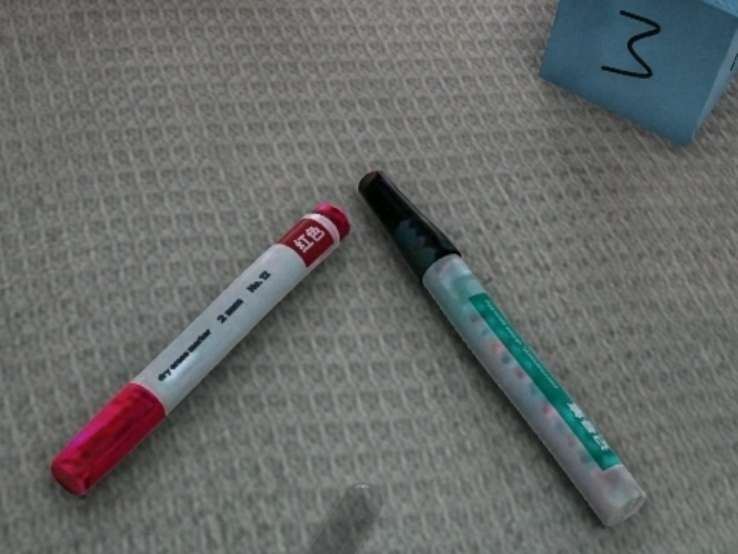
The scene depth at the clear thin tube at (357, 503) is 45 centimetres.
A string stretched from the clear thin tube at (357, 503) to the spot at (475, 545) would measure 4 centimetres.
The camera is separated from the spot at (40, 80) by 57 centimetres.
From the lens, the spot at (25, 520) is about 45 centimetres away.
As the crow flies, the spot at (571, 86) to the spot at (159, 382) is 23 centimetres.
